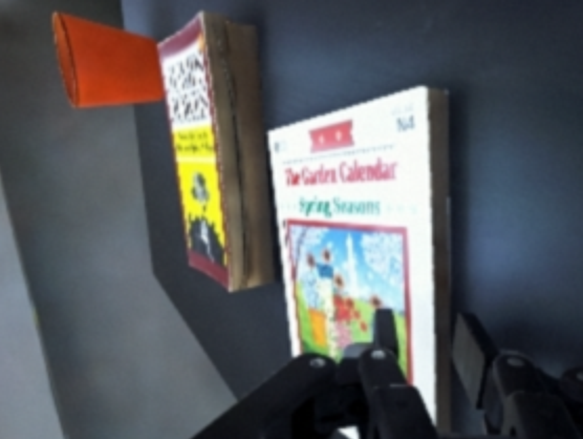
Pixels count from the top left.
1. the book at (198, 120) further than 50 centimetres from cam
No
2. the orange cup at (99, 80) further than 90 centimetres from cam
No
3. the point at (332, 265) further than 10 centimetres from cam
Yes
4. the point at (347, 374) further than 5.4 centimetres from cam
Yes
5. the point at (472, 423) further than 37 centimetres from cam
No
6. the point at (357, 307) further than 13 centimetres from cam
Yes
